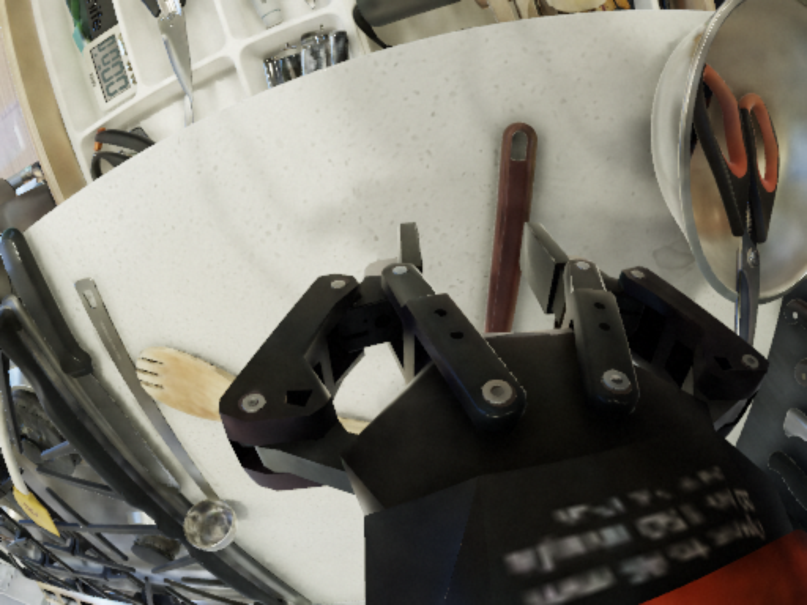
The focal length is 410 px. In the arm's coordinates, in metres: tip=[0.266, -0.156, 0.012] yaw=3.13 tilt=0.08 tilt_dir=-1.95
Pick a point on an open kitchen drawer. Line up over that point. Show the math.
Open kitchen drawer: at (38, 123)
Spot straight below the gripper: (442, 198)
Error right in the picture ~ -0.341 m
Error up in the picture ~ 0.097 m
Picture right, in the arm's axes = (cos(yaw), sin(yaw)) = (cos(3.13), sin(3.13)) = (-1.000, 0.012)
Picture up, in the arm's axes = (-sin(yaw), cos(yaw)) = (-0.012, -1.000)
Move = error right * picture right + error up * picture up = -0.341 * (-1.000, 0.012) + 0.097 * (-0.012, -1.000) = (0.340, -0.101) m
Target = tip + move = (0.266, -0.156) + (0.340, -0.101) = (0.606, -0.257) m
Length of the move = sqrt(0.340**2 + (-0.101)**2) = 0.355 m
Lined up to begin with (within 0.02 m)? 0.355 >= 0.02, so no
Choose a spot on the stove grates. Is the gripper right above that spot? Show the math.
Stove grates: at (14, 347)
Spot straight below the gripper: (442, 198)
Error right in the picture ~ -0.334 m
Error up in the picture ~ -0.065 m
Picture right, in the arm's axes = (cos(yaw), sin(yaw)) = (cos(3.13), sin(3.13)) = (-1.000, 0.012)
Picture up, in the arm's axes = (-sin(yaw), cos(yaw)) = (-0.012, -1.000)
Move = error right * picture right + error up * picture up = -0.334 * (-1.000, 0.012) + (-0.065) * (-0.012, -1.000) = (0.335, 0.061) m
Target = tip + move = (0.266, -0.156) + (0.335, 0.061) = (0.601, -0.095) m
Length of the move = sqrt(0.335**2 + 0.061**2) = 0.341 m
Lined up (within 0.02 m)? 0.341 >= 0.02, so no
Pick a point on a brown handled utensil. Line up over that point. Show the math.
Brown handled utensil: at (508, 274)
Spot straight below the gripper: (442, 198)
Error right in the picture ~ 0.041 m
Error up in the picture ~ -0.048 m
Picture right, in the arm's axes = (cos(yaw), sin(yaw)) = (cos(3.13), sin(3.13)) = (-1.000, 0.012)
Picture up, in the arm's axes = (-sin(yaw), cos(yaw)) = (-0.012, -1.000)
Move = error right * picture right + error up * picture up = 0.041 * (-1.000, 0.012) + (-0.048) * (-0.012, -1.000) = (-0.040, 0.048) m
Target = tip + move = (0.266, -0.156) + (-0.040, 0.048) = (0.226, -0.108) m
Length of the move = sqrt((-0.040)**2 + 0.048**2) = 0.062 m
Lined up to begin with (within 0.02 m)? 0.062 >= 0.02, so no
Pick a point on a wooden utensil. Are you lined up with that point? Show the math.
Wooden utensil: at (199, 378)
Spot straight below the gripper: (442, 198)
Error right in the picture ~ -0.180 m
Error up in the picture ~ -0.117 m
Picture right, in the arm's axes = (cos(yaw), sin(yaw)) = (cos(3.13), sin(3.13)) = (-1.000, 0.012)
Picture up, in the arm's axes = (-sin(yaw), cos(yaw)) = (-0.012, -1.000)
Move = error right * picture right + error up * picture up = -0.180 * (-1.000, 0.012) + (-0.117) * (-0.012, -1.000) = (0.181, 0.115) m
Target = tip + move = (0.266, -0.156) + (0.181, 0.115) = (0.447, -0.041) m
Length of the move = sqrt(0.181**2 + 0.115**2) = 0.214 m
Lined up (within 0.02 m)? 0.214 >= 0.02, so no
